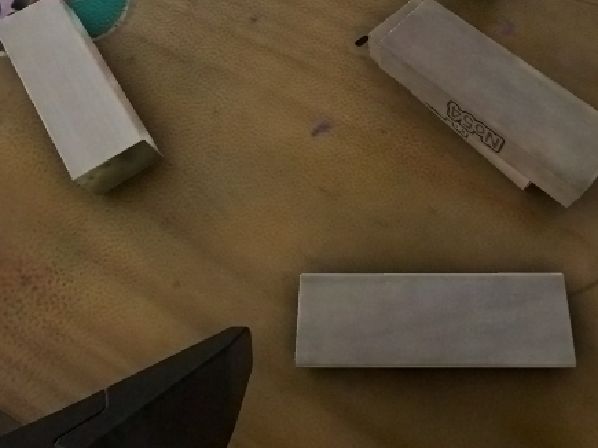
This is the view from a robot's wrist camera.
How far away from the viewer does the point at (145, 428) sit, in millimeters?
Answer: 75 mm.
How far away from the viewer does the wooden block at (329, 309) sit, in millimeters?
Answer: 135 mm.
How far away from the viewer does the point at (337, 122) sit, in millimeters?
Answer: 167 mm.
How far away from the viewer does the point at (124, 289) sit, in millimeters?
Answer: 164 mm.
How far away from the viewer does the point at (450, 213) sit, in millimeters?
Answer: 150 mm.
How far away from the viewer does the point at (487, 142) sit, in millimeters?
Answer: 135 mm.
